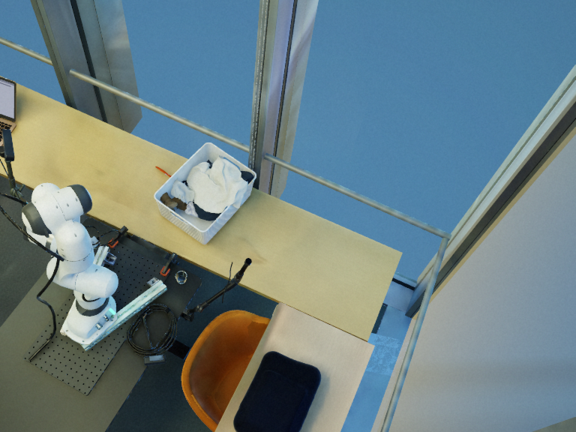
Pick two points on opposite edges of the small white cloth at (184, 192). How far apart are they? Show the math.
Physical span ≈ 11.4 cm
Edge pixels: (172, 185), (194, 198)
Apparent span = sqrt((194 - 172)^2 + (198 - 185)^2) = 26 px
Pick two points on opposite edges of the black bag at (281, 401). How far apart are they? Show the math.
Physical span ≈ 24.6 cm
Edge pixels: (248, 387), (307, 412)
Apparent span = sqrt((307 - 248)^2 + (412 - 387)^2) = 64 px
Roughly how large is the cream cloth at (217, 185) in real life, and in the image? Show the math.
Physical span ≈ 24.4 cm
Edge pixels: (196, 203), (238, 169)
Apparent span = sqrt((238 - 196)^2 + (203 - 169)^2) = 54 px
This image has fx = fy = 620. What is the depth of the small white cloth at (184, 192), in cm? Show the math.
Depth = focal length * physical span / apparent span = 620 * 11.4 / 26 = 271.8 cm
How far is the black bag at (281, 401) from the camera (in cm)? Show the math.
Depth = focal length * physical span / apparent span = 620 * 24.6 / 64 = 238.3 cm
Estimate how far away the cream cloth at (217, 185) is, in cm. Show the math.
Depth = focal length * physical span / apparent span = 620 * 24.4 / 54 = 280.1 cm
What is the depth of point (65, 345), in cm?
246.5
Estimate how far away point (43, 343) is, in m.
2.46
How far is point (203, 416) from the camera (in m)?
2.49
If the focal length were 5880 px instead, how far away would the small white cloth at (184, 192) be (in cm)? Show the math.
Depth = focal length * physical span / apparent span = 5880 * 11.4 / 26 = 2578.2 cm
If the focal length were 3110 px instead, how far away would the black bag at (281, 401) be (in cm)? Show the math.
Depth = focal length * physical span / apparent span = 3110 * 24.6 / 64 = 1195.4 cm
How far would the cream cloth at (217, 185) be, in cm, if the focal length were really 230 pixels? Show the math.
Depth = focal length * physical span / apparent span = 230 * 24.4 / 54 = 103.9 cm
